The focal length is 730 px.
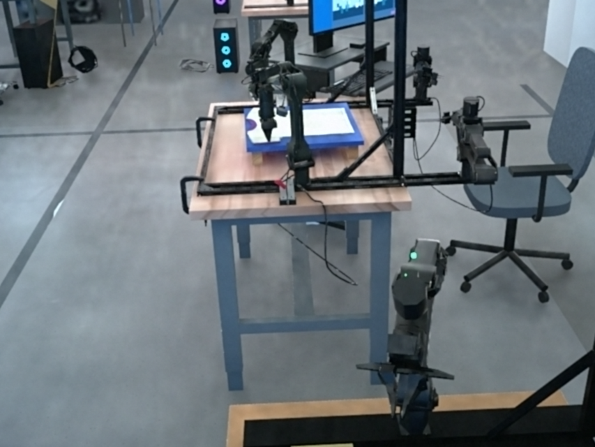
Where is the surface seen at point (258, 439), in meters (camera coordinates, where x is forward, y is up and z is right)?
(1.523, -0.451, -0.082)

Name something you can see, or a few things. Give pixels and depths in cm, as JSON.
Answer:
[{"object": "board", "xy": [349, 148], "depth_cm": 289.2}, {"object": "shirt", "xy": [319, 121], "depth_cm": 306.9}]

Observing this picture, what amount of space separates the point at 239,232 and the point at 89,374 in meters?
1.128

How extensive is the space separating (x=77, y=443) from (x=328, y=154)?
4.836 feet

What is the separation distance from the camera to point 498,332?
327.9 cm

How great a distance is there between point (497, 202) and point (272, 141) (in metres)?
1.160

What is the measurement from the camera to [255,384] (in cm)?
300.2

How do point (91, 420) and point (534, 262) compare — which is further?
point (534, 262)

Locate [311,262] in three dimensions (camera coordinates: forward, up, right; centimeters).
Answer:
(387.5, -20.9, 7.4)

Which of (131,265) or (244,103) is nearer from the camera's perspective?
(244,103)

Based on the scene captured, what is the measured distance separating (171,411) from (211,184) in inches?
36.13

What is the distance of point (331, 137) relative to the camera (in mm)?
2899

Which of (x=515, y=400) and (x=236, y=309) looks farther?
(x=236, y=309)

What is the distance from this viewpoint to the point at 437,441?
4.970ft

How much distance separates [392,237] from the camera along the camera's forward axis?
4108mm

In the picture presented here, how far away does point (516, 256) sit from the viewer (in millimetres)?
3628

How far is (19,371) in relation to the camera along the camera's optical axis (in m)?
3.119

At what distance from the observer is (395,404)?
1188mm
